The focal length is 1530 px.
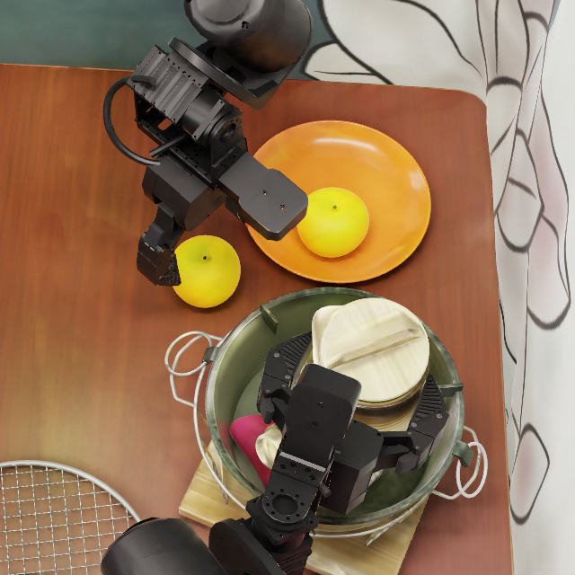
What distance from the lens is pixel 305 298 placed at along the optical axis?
4.624 feet

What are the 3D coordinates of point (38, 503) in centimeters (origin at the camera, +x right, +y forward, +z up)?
(-24.0, 146.6, -20.8)

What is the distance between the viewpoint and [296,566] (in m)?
1.18

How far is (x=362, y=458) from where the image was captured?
1.23 m

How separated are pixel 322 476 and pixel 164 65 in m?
0.37

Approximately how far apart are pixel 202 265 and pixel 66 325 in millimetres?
156

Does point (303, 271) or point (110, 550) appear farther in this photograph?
point (303, 271)

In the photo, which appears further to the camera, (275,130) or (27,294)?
(275,130)

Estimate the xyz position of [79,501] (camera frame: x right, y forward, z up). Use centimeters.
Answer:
(-20.0, 146.9, -20.6)

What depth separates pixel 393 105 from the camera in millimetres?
1703

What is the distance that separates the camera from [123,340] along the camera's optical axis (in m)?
1.55

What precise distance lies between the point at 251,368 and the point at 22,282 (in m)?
0.29

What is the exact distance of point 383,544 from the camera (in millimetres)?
1434

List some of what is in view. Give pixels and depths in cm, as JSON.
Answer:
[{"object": "round metal container", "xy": [225, 387], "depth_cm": 138.9}, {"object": "round wire grill", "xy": [99, 482], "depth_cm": 146.8}, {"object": "orange", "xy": [205, 288], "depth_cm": 152.7}]

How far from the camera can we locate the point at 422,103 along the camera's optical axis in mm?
1706

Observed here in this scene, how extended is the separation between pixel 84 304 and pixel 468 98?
1.615ft

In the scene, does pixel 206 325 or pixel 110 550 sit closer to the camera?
pixel 110 550

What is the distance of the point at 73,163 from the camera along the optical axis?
5.404 feet
